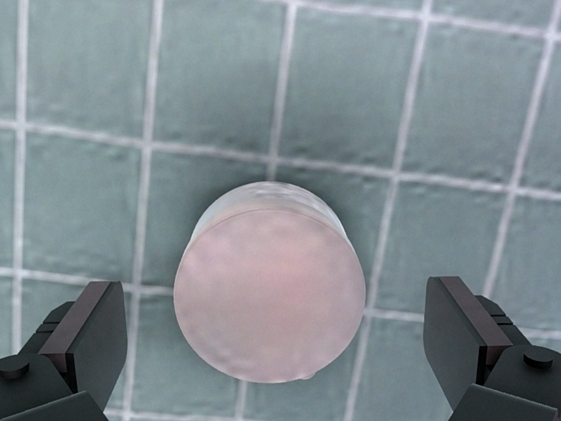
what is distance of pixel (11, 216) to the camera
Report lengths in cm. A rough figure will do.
About 19 centimeters
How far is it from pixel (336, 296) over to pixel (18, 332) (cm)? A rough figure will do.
About 11 centimeters
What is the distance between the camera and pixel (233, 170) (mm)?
About 186 millimeters
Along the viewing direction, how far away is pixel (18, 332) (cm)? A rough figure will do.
About 20 centimeters
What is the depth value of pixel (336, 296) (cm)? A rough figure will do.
About 16 centimeters
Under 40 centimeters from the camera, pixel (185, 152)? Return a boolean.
True
